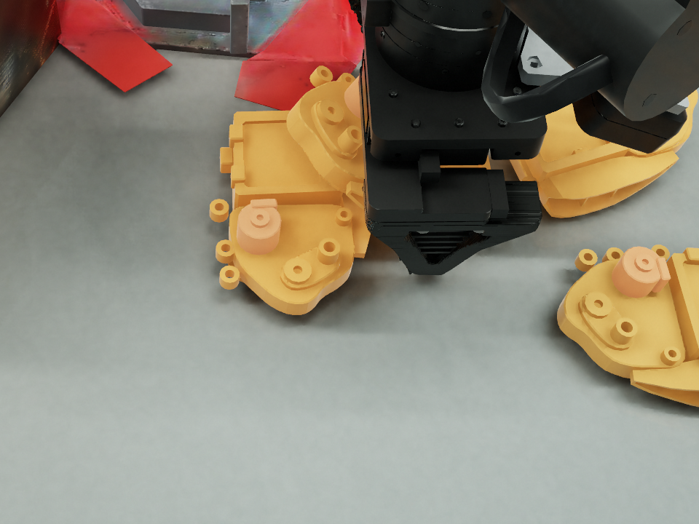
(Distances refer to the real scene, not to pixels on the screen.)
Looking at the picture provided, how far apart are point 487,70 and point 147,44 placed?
23.3cm

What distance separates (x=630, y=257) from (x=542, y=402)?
73mm

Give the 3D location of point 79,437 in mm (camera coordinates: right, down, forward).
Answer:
(-108, 70, 415)

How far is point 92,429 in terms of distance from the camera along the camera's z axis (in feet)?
1.37

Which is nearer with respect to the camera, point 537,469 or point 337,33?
point 537,469

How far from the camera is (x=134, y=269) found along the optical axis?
1.500 feet

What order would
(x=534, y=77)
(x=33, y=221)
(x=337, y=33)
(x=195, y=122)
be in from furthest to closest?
(x=337, y=33) → (x=195, y=122) → (x=33, y=221) → (x=534, y=77)

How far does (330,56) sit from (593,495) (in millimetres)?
247

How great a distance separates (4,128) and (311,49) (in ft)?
0.51

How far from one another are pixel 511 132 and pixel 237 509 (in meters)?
0.18

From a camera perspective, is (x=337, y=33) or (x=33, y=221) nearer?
(x=33, y=221)

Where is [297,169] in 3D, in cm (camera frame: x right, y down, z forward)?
(-2.3, -4.1, 46.5)

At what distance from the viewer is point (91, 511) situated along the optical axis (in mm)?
400

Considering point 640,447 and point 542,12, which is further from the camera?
point 640,447

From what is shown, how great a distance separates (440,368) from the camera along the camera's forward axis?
0.45 metres

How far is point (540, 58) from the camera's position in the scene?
0.39 meters

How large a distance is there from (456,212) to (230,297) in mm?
118

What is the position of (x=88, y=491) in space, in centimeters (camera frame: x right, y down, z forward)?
(-10.2, 9.0, 40.4)

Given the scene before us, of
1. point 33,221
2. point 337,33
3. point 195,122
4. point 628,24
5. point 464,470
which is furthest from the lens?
point 337,33

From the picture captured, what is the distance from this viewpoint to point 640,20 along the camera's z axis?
0.28 meters

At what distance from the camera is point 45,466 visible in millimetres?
407

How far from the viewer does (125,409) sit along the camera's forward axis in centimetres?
42.4

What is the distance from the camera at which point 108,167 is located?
483mm
